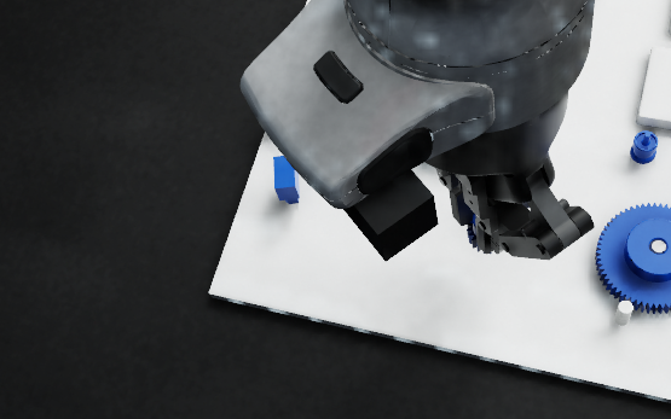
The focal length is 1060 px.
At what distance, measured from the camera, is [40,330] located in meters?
0.628

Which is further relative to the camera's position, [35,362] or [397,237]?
[35,362]

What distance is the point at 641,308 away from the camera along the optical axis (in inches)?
22.61

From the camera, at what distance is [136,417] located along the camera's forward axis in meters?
0.596

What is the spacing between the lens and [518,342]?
579 mm

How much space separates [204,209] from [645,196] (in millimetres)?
259

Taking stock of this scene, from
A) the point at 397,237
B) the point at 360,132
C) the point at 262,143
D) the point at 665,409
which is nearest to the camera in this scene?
the point at 360,132

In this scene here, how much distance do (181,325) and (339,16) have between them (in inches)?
11.29

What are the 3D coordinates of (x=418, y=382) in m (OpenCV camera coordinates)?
(0.046, 0.095, 0.583)

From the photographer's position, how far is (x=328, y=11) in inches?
15.12

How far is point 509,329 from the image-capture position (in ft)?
1.911

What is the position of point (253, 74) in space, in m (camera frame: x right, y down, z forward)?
(-0.030, -0.050, 0.390)

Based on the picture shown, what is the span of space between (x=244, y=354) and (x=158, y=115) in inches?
6.88

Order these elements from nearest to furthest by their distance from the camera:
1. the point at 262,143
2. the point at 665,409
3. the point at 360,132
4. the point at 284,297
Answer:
the point at 360,132 < the point at 665,409 < the point at 284,297 < the point at 262,143

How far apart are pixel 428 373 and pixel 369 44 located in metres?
0.264

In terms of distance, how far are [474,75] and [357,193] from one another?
60 millimetres

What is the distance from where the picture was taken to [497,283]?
0.595 metres

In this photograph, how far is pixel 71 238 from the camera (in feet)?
2.138

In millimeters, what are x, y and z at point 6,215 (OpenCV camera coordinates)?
(-207, 4, 665)

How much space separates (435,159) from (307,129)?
0.076 m

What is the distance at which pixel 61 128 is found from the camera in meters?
0.688

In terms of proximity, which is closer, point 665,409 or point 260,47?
point 665,409

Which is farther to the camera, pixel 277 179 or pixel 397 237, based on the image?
pixel 277 179
